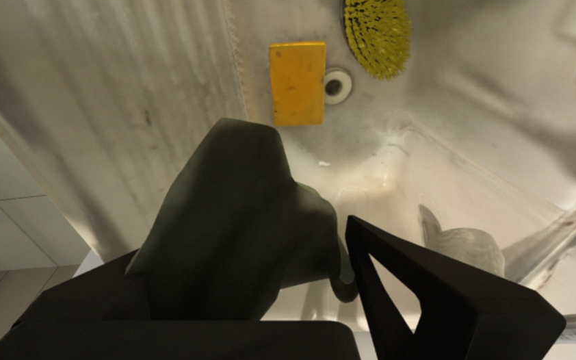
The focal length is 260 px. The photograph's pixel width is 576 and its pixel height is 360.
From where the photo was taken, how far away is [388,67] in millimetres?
326

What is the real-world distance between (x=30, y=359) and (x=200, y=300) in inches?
1.67

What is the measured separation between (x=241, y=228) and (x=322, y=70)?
0.972 feet

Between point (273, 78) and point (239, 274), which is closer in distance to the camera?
point (239, 274)

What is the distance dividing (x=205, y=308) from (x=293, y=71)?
31.1 cm

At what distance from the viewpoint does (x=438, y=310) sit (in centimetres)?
7.3

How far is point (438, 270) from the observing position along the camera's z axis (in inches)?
2.99

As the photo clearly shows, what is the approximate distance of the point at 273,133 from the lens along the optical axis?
95mm

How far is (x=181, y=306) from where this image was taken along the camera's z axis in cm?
8.0

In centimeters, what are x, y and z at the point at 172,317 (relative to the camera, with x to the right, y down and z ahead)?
(-3.5, 4.1, 7.9)

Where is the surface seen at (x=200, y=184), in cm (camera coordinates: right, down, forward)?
(-2.6, 0.1, 7.6)

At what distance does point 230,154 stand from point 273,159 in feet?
0.060

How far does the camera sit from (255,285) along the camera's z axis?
9.4 centimetres

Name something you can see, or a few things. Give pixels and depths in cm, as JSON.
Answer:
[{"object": "dark green cloth", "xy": [224, 247], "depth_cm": 8.7}, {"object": "yellow sponge", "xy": [301, 61], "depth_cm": 32.8}, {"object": "yellow bristled scrub brush", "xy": [373, 16], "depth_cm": 30.3}]

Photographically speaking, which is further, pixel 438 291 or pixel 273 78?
pixel 273 78

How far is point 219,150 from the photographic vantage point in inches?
3.14

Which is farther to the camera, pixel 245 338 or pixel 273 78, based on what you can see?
pixel 273 78

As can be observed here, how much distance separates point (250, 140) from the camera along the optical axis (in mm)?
89
